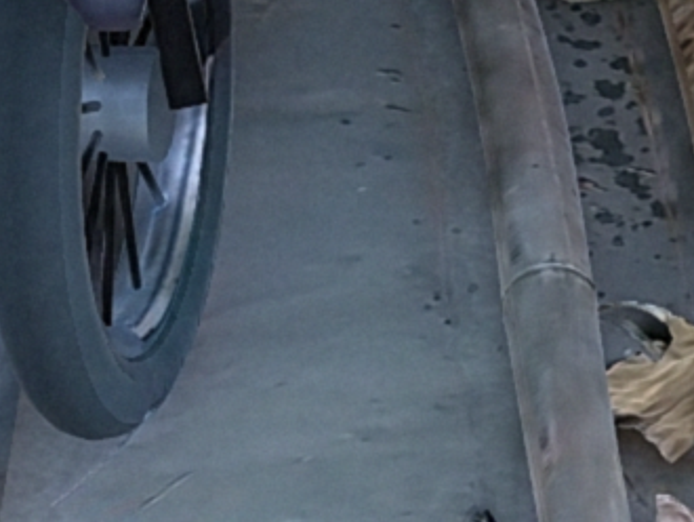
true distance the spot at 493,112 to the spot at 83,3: 0.7 metres.
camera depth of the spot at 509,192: 4.5 metres.
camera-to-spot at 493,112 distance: 4.6 metres.
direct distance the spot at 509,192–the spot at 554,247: 0.1 metres.
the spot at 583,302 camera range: 4.4 metres.
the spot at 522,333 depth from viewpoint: 4.4 metres.
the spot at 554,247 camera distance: 4.4 metres.
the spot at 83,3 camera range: 4.0 metres.
